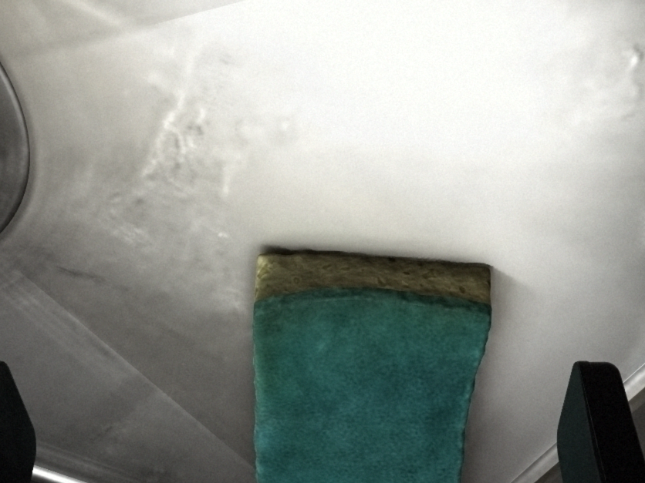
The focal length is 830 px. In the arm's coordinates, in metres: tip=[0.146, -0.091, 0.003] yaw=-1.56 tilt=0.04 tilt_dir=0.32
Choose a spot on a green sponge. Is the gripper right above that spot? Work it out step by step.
Green sponge: at (361, 363)
Spot straight below the gripper: (324, 86)
Offset right in the picture ≈ 0.010 m
Offset up in the picture ≈ -0.083 m
Picture right, in the arm's axes = (cos(yaw), sin(yaw)) = (cos(-1.56), sin(-1.56)) = (0.011, -1.000)
Picture up, in the arm's axes = (-sin(yaw), cos(yaw)) = (1.000, 0.011)
Move = offset right × picture right + offset up × picture up = 0.010 × (0.011, -1.000) + (-0.083) × (1.000, 0.011) = (-0.083, -0.011) m
Target = tip + move = (0.146, -0.091) + (-0.083, -0.011) = (0.063, -0.102) m
Distance to move = √((-0.083)² + (-0.011)²) = 0.084 m
Lined up (within 0.02 m)? 0.084 ≥ 0.02, so no
